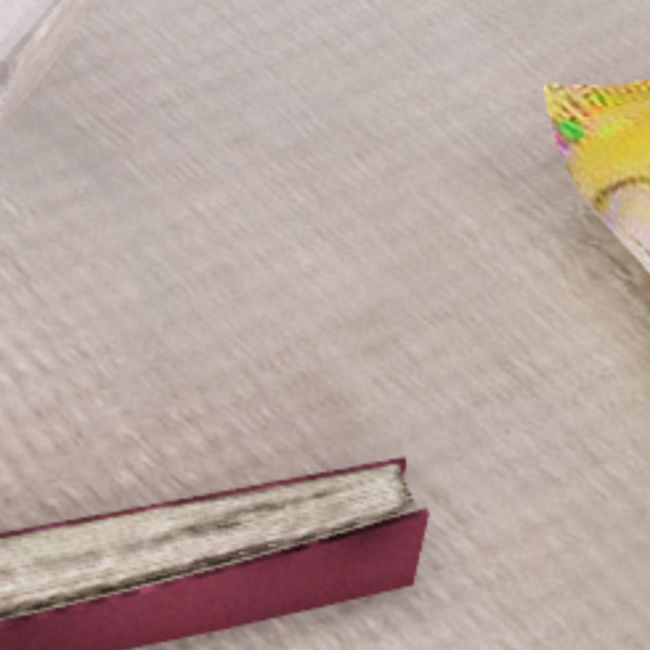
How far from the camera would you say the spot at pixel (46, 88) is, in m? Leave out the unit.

1.27

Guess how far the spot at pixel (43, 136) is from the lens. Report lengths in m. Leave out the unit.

1.26

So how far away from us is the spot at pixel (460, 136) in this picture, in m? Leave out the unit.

1.28

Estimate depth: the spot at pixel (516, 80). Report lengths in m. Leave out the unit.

1.31

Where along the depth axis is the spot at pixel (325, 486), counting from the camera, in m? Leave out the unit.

1.14

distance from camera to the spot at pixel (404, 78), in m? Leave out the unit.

1.30

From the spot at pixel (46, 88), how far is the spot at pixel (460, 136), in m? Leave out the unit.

0.12

